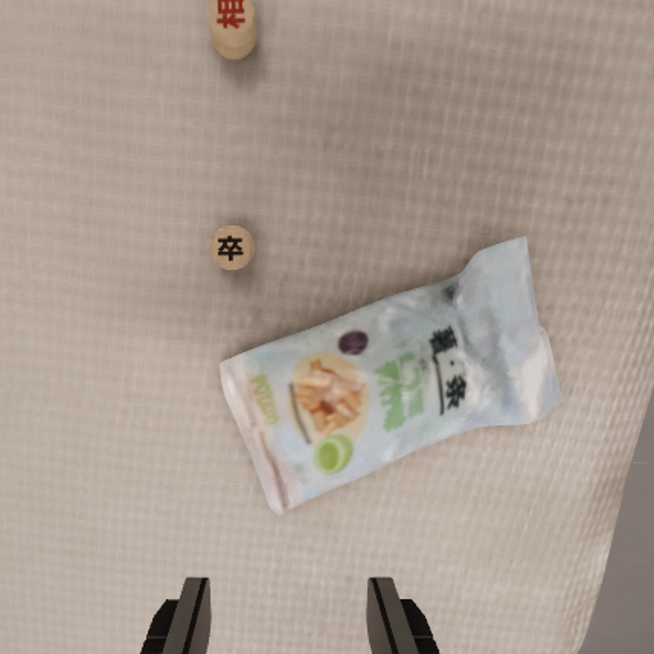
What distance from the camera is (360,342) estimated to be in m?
0.211

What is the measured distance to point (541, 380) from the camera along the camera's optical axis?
24.3cm

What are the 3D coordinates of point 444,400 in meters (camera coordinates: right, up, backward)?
(0.067, -0.042, -0.224)

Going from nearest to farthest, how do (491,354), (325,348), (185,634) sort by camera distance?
(185,634) → (325,348) → (491,354)

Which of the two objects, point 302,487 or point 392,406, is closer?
point 392,406

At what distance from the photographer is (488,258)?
21.6 centimetres

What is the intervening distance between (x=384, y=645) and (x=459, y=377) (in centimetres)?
14.8

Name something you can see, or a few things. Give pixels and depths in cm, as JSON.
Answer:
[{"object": "wooden disc", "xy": [237, 16], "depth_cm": 16.3}]

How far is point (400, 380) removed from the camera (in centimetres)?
21.4

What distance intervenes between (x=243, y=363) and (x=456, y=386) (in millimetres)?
130

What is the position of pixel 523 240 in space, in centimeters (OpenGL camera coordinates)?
(10.7, 5.0, -21.1)

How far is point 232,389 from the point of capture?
8.62 inches

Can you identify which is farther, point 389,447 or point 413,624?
point 389,447

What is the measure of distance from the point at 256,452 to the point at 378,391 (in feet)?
0.295

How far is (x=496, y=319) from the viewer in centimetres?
22.6

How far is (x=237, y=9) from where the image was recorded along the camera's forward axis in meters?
0.162

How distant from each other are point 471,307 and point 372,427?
94mm

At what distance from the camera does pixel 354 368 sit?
20.9cm
